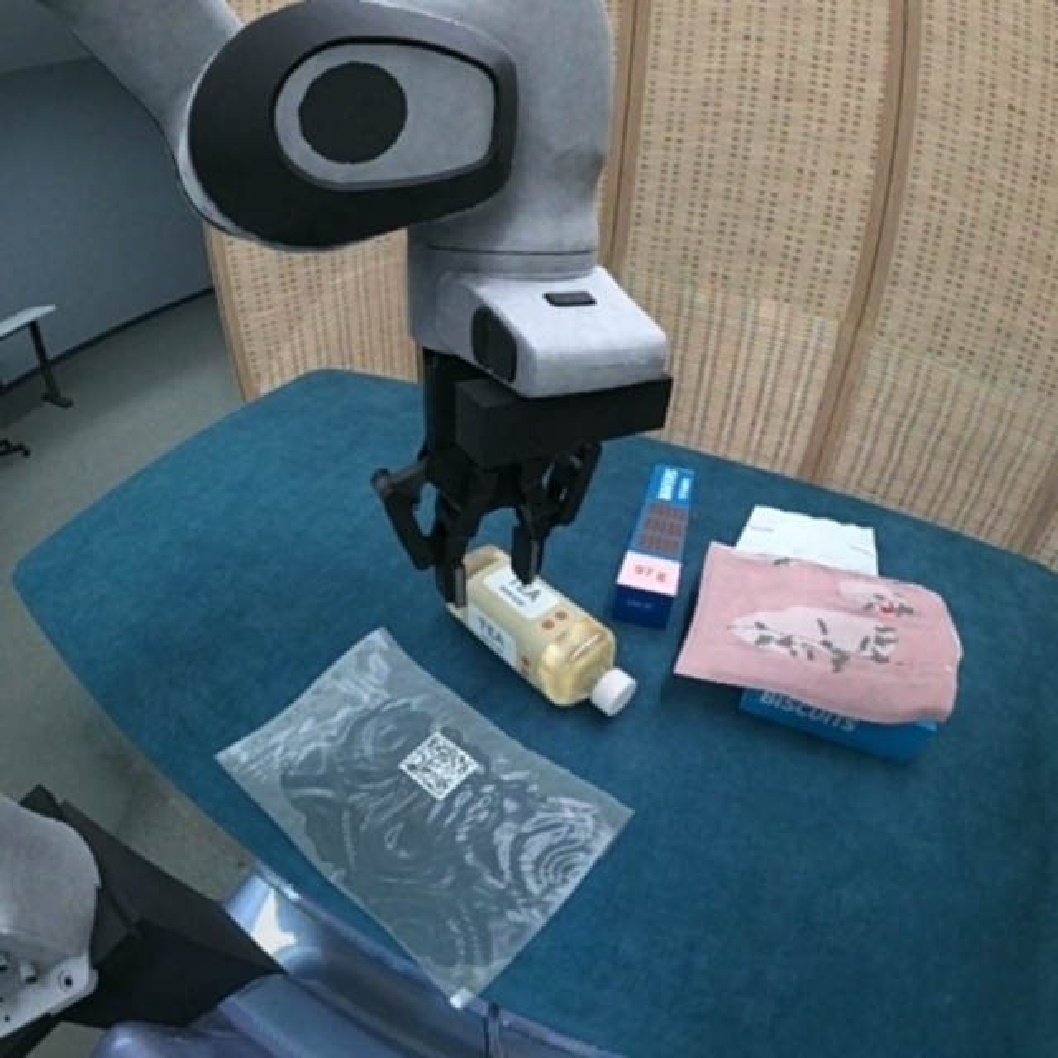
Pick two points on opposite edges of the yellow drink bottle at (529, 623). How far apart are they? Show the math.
Physical size ≈ 7.2 cm
Edges: (502, 657), (556, 590)
Size in pixels = √((556 - 502)² + (657 - 590)²) = 86 px
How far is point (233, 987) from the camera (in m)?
0.357
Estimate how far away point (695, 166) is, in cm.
79.7
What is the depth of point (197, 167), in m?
0.114
